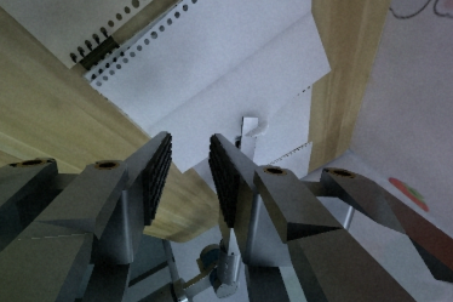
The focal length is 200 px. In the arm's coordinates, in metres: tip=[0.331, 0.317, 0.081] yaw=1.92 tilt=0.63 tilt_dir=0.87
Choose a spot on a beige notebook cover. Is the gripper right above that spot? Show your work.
Beige notebook cover: pixel (47, 18)
Where the gripper would land: (150, 64)
Offset right in the picture ≈ -0.080 m
Offset up in the picture ≈ 0.041 m
Picture right, in the arm's axes = (cos(yaw), sin(yaw)) = (cos(1.92), sin(1.92)) = (-0.342, 0.940)
Picture up, in the arm's axes = (-sin(yaw), cos(yaw)) = (-0.940, -0.342)
Move = offset right * picture right + offset up * picture up = -0.080 * (-0.342, 0.940) + 0.041 * (-0.940, -0.342) = (-0.011, -0.089) m
Goal = tip + move = (0.331, 0.317) + (-0.011, -0.089) = (0.320, 0.228) m
Distance to move = sqrt((-0.011)^2 + (-0.089)^2) = 0.090 m
Lined up (within 0.02 m)? 0.090 >= 0.02, so no
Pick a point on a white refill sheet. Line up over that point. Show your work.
White refill sheet: pixel (234, 33)
Where the gripper would land: (150, 64)
Offset right in the picture ≈ 0.097 m
Offset up in the picture ≈ 0.026 m
Picture right, in the arm's axes = (cos(yaw), sin(yaw)) = (cos(1.92), sin(1.92)) = (-0.342, 0.940)
Picture up, in the arm's axes = (-sin(yaw), cos(yaw)) = (-0.940, -0.342)
Move = offset right * picture right + offset up * picture up = 0.097 * (-0.342, 0.940) + 0.026 * (-0.940, -0.342) = (-0.058, 0.082) m
Goal = tip + move = (0.331, 0.317) + (-0.058, 0.082) = (0.273, 0.399) m
Distance to move = sqrt((-0.058)^2 + 0.082^2) = 0.100 m
Lined up to begin with (within 0.02 m)? 0.100 >= 0.02, so no
